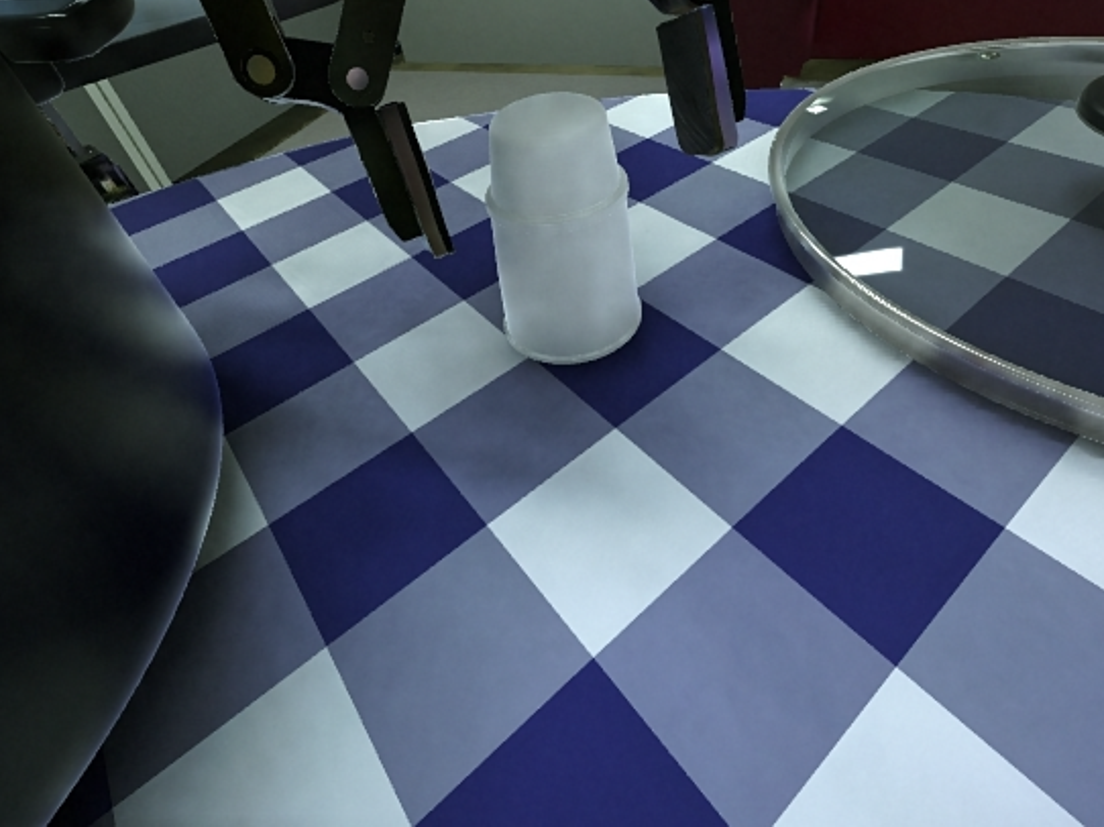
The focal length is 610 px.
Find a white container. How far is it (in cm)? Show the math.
Location: (581, 316)
Edge pixels: (542, 94), (581, 362)
Apparent size = √((581 - 542)² + (362 - 94)²) = 271 px
Real size ≈ 7.7 cm
Distance from the camera = focal length × real size / apparent size = 610 × 7.7 / 271 = 17.3 cm
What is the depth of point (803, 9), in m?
0.715
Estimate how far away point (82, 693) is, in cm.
10.6
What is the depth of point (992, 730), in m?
0.109
